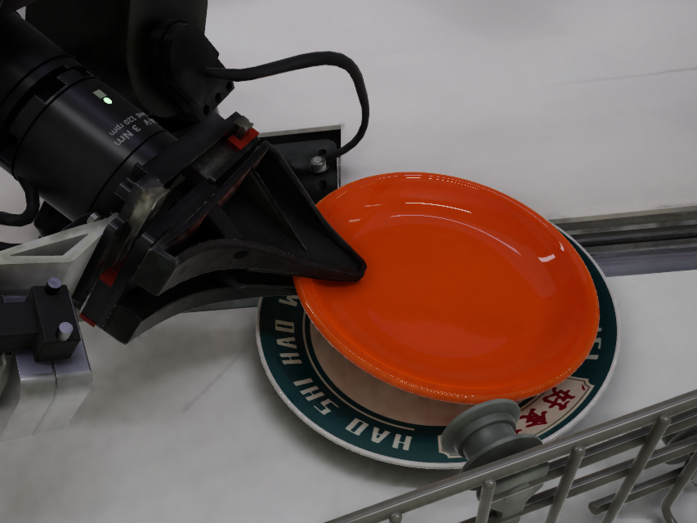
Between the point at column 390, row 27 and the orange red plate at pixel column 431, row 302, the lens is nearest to the orange red plate at pixel column 431, row 302.
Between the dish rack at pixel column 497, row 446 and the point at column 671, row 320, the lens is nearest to the dish rack at pixel column 497, row 446.
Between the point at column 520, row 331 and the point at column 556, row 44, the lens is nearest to the point at column 520, row 331.
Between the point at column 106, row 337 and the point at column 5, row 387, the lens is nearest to the point at column 5, row 387.
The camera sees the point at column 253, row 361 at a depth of 0.34 metres.
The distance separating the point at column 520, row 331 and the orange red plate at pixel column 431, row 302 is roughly 0.05 metres.
